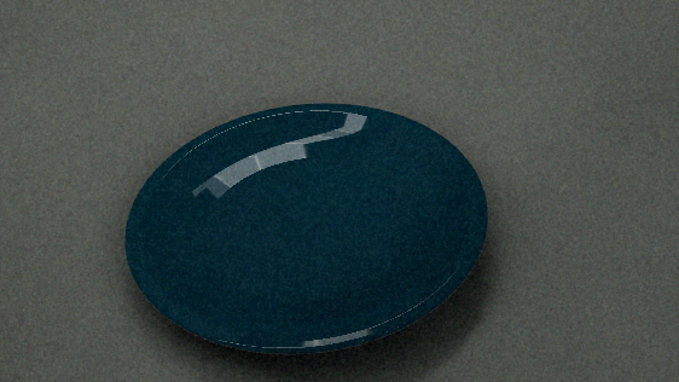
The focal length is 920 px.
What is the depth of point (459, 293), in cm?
24.9
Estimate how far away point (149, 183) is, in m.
0.267
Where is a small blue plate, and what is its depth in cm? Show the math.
Location: (221, 231)
Edges: (125, 228), (486, 228)
Apparent size = 486 - 125 = 361 px
Real size: about 9.8 cm
Depth = focal length * real size / apparent size = 920 * 9.8 / 361 = 25.0 cm
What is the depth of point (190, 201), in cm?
26.7
